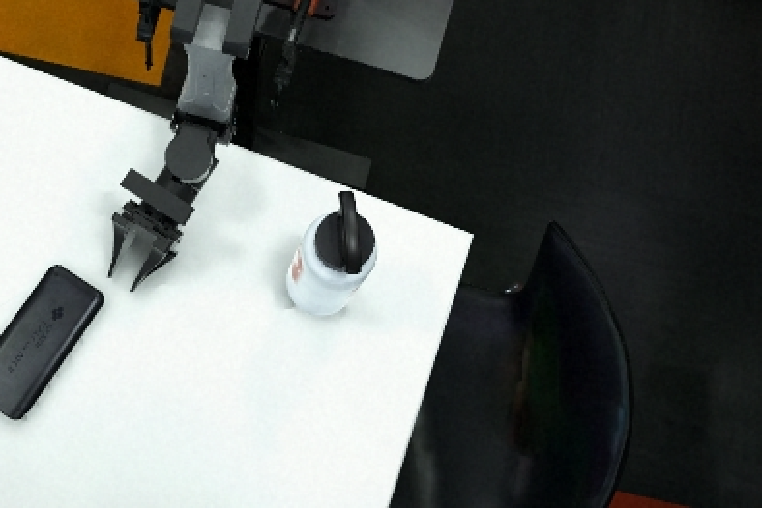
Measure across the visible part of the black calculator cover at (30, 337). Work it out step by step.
Real size ≈ 8.4 cm
Opposite edges: (9, 323), (63, 360)
Size in pixels = √((63 - 9)² + (360 - 323)²) = 65 px
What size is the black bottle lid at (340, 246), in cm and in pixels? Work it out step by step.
Real size ≈ 7.2 cm
Opposite edges: (328, 266), (361, 214)
Size in pixels = √((361 - 328)² + (266 - 214)²) = 62 px
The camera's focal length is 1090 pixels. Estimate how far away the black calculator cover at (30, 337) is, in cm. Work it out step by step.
Distance = focal length × real size / size in pixels = 1090 × 8.4 / 65 = 140.9 cm
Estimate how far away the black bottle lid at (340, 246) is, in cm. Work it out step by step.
Distance = focal length × real size / size in pixels = 1090 × 7.2 / 62 = 126.6 cm
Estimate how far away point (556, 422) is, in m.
1.541
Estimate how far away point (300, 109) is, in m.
2.334
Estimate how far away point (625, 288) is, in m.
2.239
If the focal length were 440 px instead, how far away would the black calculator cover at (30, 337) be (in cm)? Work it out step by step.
Distance = focal length × real size / size in pixels = 440 × 8.4 / 65 = 56.9 cm
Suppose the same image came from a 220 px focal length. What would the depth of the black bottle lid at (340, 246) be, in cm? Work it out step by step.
Distance = focal length × real size / size in pixels = 220 × 7.2 / 62 = 25.5 cm
